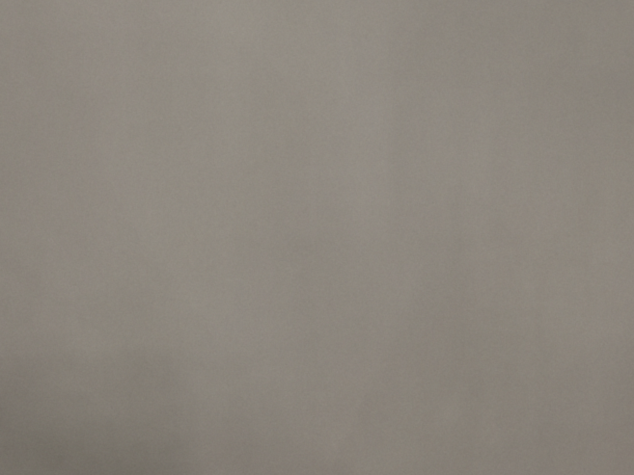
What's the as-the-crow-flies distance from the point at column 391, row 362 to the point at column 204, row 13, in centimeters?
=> 4.9 centimeters
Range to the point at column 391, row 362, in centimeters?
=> 9.8 centimeters
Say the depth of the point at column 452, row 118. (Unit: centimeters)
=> 8.5 centimeters
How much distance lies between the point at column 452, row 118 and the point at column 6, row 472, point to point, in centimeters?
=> 7.8 centimeters
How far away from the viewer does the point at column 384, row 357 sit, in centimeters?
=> 9.8 centimeters
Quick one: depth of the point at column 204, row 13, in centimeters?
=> 8.0 centimeters
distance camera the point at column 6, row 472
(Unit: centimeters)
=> 10.7 centimeters
